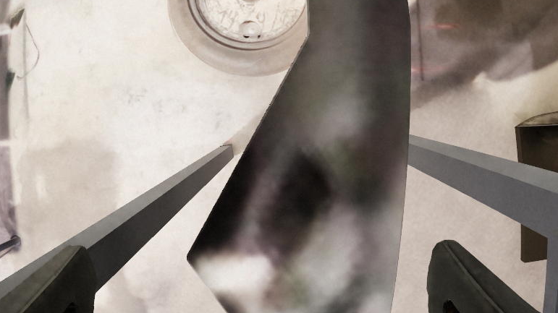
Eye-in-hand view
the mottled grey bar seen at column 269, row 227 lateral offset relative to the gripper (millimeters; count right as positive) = 4
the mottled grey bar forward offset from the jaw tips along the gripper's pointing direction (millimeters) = 41
